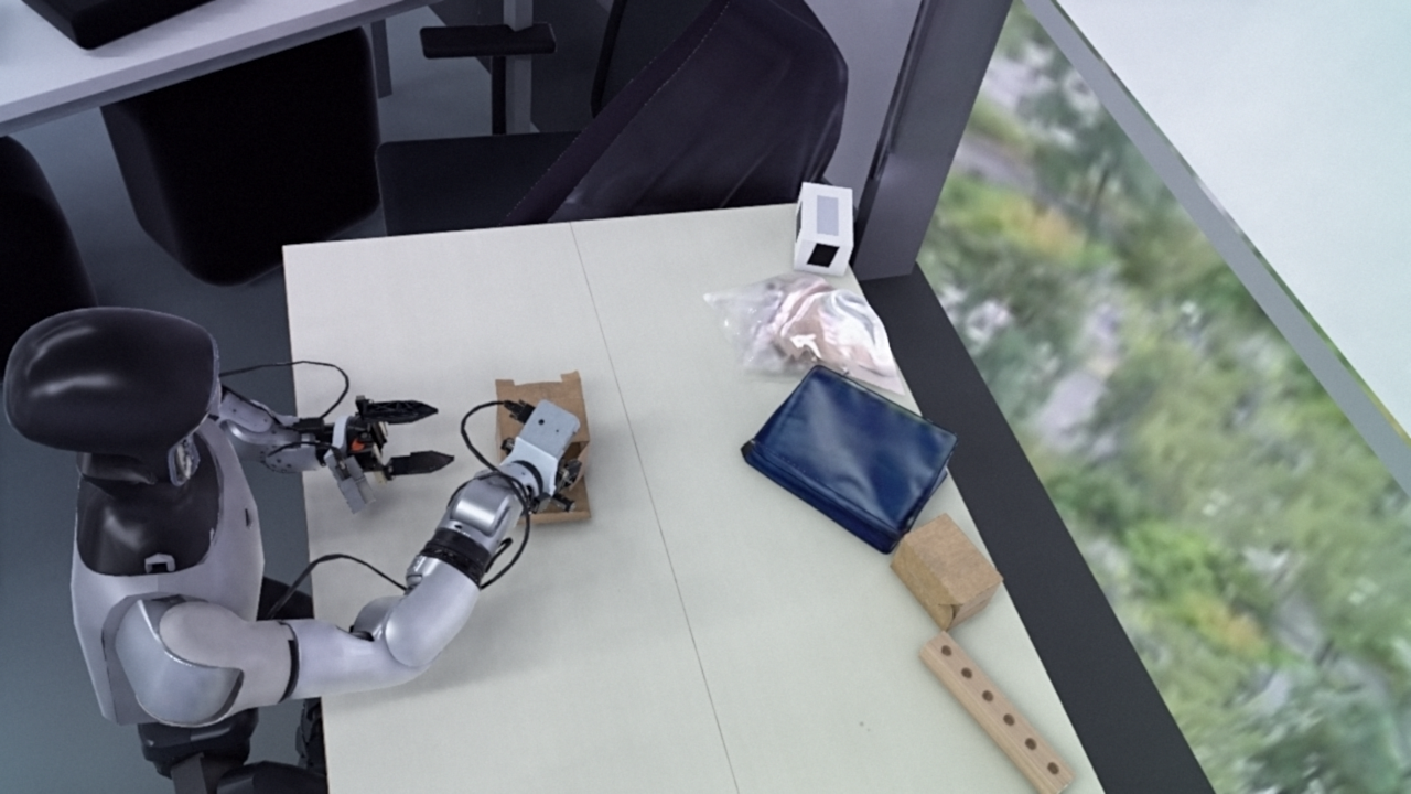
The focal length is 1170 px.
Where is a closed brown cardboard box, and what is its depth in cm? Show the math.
Pixel: (947, 565)
Opposite edges: (912, 530), (978, 612)
Span in the image = √((978 - 912)² + (612 - 530)²) = 105 px
Physical span ≈ 12.2 cm
Depth = focal length × physical span / span in the image = 1170 × 12.2 / 105 = 135.9 cm
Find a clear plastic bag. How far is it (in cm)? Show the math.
Pixel: (819, 317)
Opposite edges: (717, 320), (886, 335)
Span in the image = √((886 - 717)² + (335 - 320)²) = 170 px
Physical span ≈ 23.3 cm
Depth = focal length × physical span / span in the image = 1170 × 23.3 / 170 = 160.4 cm
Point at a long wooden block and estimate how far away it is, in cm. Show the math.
Pixel: (1000, 729)
Opposite edges: (928, 641), (1063, 789)
Span in the image = √((1063 - 928)² + (789 - 641)²) = 200 px
Physical span ≈ 20.2 cm
Depth = focal length × physical span / span in the image = 1170 × 20.2 / 200 = 118.2 cm
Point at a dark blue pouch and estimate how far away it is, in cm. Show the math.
Pixel: (829, 428)
Opposite edges: (782, 403), (928, 500)
Span in the image = √((928 - 782)² + (500 - 403)²) = 175 px
Physical span ≈ 21.7 cm
Depth = focal length × physical span / span in the image = 1170 × 21.7 / 175 = 145.1 cm
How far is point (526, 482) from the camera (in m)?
1.182
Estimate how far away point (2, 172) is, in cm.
210.9
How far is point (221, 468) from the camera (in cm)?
101.0
